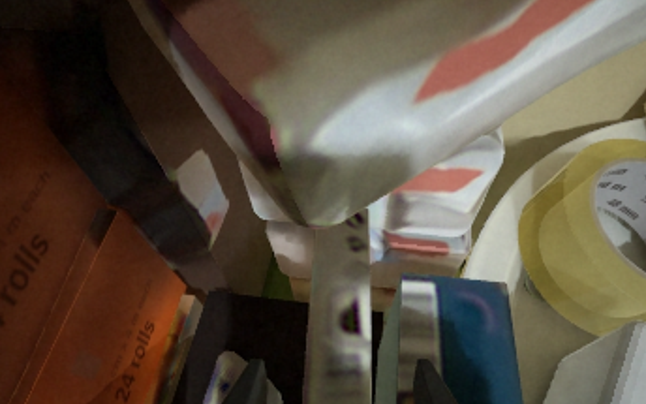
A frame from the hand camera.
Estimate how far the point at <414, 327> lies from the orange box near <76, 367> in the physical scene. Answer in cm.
approximately 14 cm

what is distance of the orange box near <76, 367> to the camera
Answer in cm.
approximately 16 cm

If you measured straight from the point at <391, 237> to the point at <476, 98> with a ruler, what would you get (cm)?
approximately 11 cm

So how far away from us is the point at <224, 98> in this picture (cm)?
approximately 6 cm

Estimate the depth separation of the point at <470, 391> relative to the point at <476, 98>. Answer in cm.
approximately 4 cm

